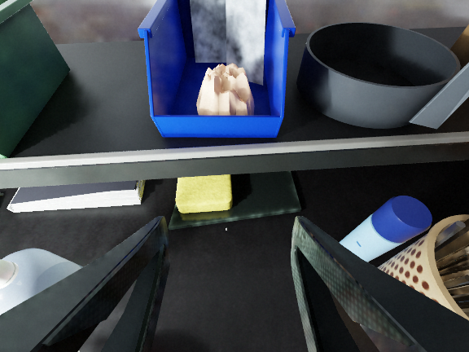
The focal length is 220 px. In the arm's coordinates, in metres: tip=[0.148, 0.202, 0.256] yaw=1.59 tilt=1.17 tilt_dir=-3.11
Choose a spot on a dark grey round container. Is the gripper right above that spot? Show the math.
Dark grey round container: pixel (383, 109)
Spot straight below the gripper: (231, 297)
Error right in the image: about 0.135 m
Error up in the image: about 0.122 m
Image right, in the arm's axes = (cos(yaw), sin(yaw)) = (cos(1.59), sin(1.59)) = (-0.019, 1.000)
Image up, in the arm's axes = (-sin(yaw), cos(yaw)) = (-1.000, -0.019)
Move = error right * image right + error up * image up = 0.135 * (-0.019, 1.000) + 0.122 * (-1.000, -0.019) = (-0.125, 0.133) m
New position = tip + move = (0.148, 0.202) + (-0.125, 0.133) = (0.023, 0.335) m
Length of the move = sqrt((-0.125)^2 + 0.133^2) = 0.183 m
Lined up (within 0.02 m)? 0.183 >= 0.02, so no
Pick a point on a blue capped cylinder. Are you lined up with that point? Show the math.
Blue capped cylinder: pixel (374, 243)
Spot straight below the gripper: (231, 297)
Error right in the image: about 0.148 m
Error up in the image: about 0.037 m
Image right, in the arm's axes = (cos(yaw), sin(yaw)) = (cos(1.59), sin(1.59)) = (-0.019, 1.000)
Image up, in the arm's axes = (-sin(yaw), cos(yaw)) = (-1.000, -0.019)
Move = error right * image right + error up * image up = 0.148 * (-0.019, 1.000) + 0.037 * (-1.000, -0.019) = (-0.040, 0.147) m
New position = tip + move = (0.148, 0.202) + (-0.040, 0.147) = (0.108, 0.349) m
Length of the move = sqrt((-0.040)^2 + 0.147^2) = 0.152 m
Lined up (within 0.02 m)? 0.152 >= 0.02, so no
